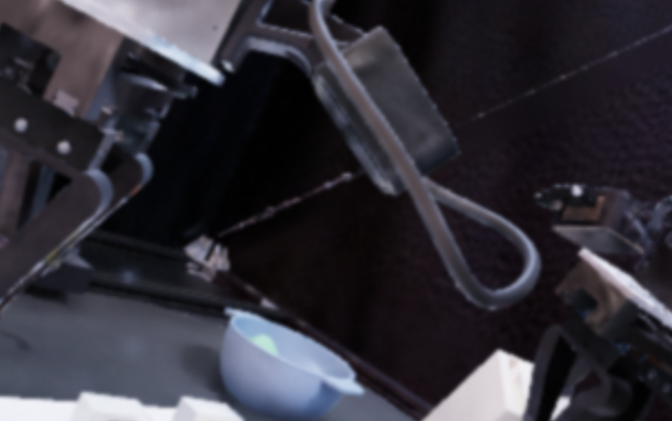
real distance point (x=61, y=7) to point (x=161, y=250) - 0.88 m.
measured distance the blue bowl at (x=301, y=390) to point (x=243, y=315) - 0.11 m.
point (x=435, y=304)–point (x=359, y=174) distance - 0.20 m.
shallower of point (x=243, y=315) and point (x=359, y=174) - Point (x=243, y=315).
3D distance between point (x=305, y=355) and point (x=248, y=379) - 0.11 m.
